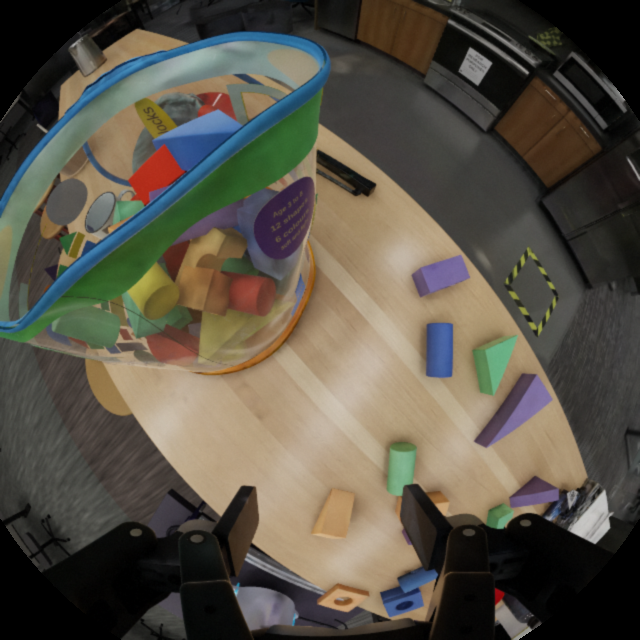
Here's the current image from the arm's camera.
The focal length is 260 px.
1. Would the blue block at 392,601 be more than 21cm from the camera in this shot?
Yes.
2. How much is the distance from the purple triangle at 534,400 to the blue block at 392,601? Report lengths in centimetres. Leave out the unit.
46.4
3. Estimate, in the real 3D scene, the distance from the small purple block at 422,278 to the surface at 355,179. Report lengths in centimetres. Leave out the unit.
18.6
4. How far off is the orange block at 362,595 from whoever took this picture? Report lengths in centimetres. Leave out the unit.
29.1
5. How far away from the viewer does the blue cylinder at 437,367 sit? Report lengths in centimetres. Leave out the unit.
32.1
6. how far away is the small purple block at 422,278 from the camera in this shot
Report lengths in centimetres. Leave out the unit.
33.8
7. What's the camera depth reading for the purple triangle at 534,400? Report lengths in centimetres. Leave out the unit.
31.2
